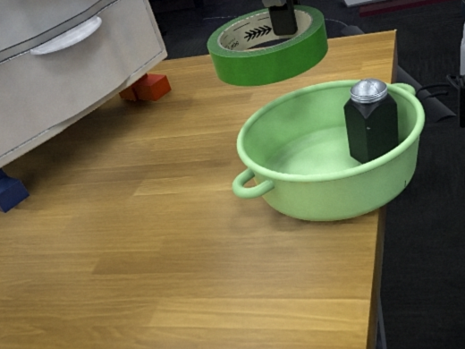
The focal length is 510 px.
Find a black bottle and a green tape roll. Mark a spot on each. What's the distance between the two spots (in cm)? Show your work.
Black bottle: pixel (370, 141), depth ≈ 43.4 cm
Green tape roll: pixel (249, 25), depth ≈ 45.3 cm
Gap in the image plane ≈ 14.9 cm
Depth gap = 45.3 − 43.4 = 1.9 cm
Total distance = √(gap in the image plane² + depth gap²) = √(14.9² + 1.9²) = 15.0 cm
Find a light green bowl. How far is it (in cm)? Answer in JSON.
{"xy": [301, 132], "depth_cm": 50.2}
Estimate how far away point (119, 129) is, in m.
0.625
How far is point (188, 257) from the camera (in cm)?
42.0
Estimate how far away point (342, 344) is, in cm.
32.6
